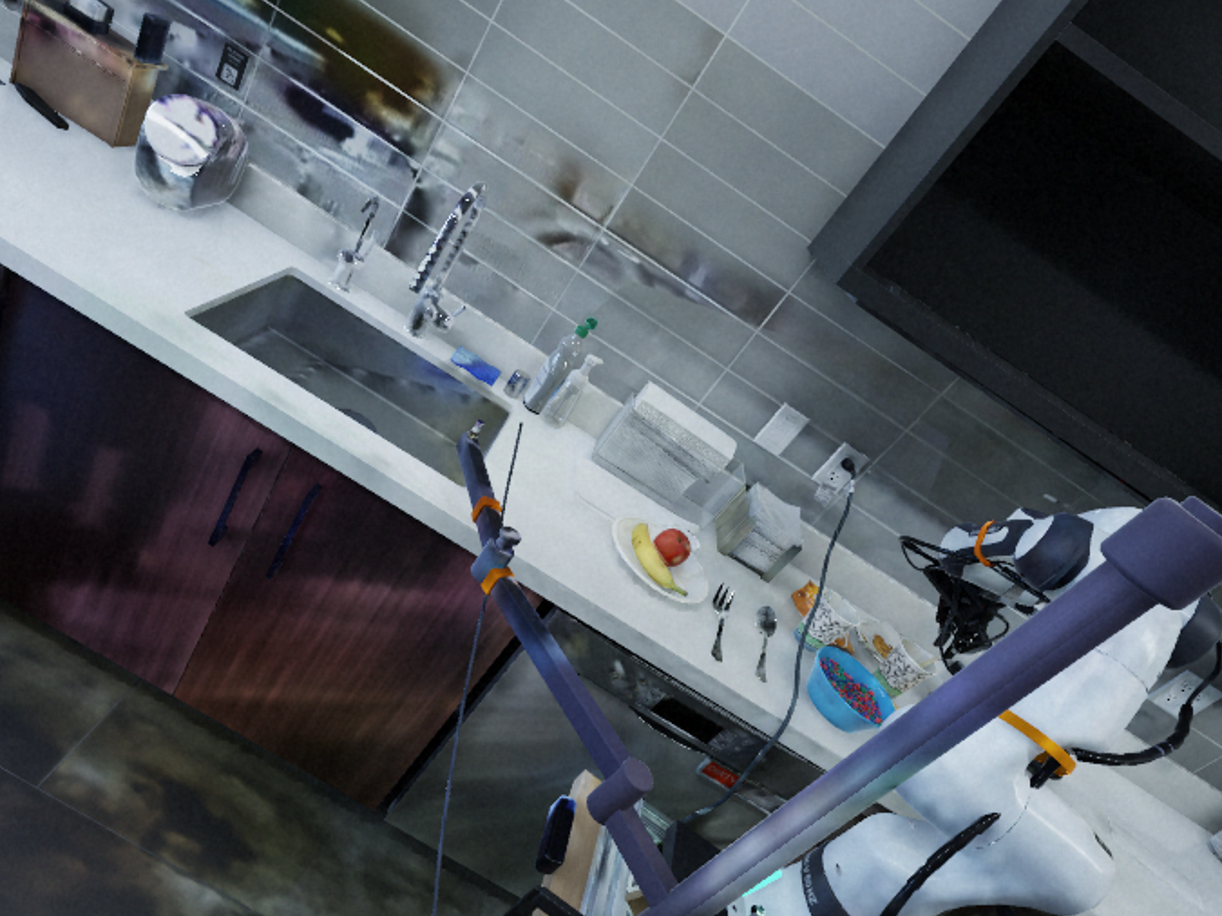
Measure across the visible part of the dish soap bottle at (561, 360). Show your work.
Actual size ≈ 24.9 cm
Opposite edges: (528, 410), (591, 316)
Size in pixels = √((591 - 528)² + (410 - 316)²) = 113 px
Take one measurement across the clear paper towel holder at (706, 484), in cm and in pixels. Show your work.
Actual size ≈ 31.4 cm
Opposite edges: (610, 423), (728, 501)
Size in pixels = √((728 - 610)² + (501 - 423)²) = 141 px
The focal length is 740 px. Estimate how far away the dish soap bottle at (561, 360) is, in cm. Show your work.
Distance = focal length × actual size / size in pixels = 740 × 24.9 / 113 = 163.1 cm
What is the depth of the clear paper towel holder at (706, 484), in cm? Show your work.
Distance = focal length × actual size / size in pixels = 740 × 31.4 / 141 = 164.8 cm
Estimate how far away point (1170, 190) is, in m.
1.32
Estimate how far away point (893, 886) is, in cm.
81.0
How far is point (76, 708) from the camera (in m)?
1.53
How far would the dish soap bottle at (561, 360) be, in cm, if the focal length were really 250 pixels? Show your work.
Distance = focal length × actual size / size in pixels = 250 × 24.9 / 113 = 55.1 cm
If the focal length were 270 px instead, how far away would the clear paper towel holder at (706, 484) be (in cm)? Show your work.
Distance = focal length × actual size / size in pixels = 270 × 31.4 / 141 = 60.1 cm
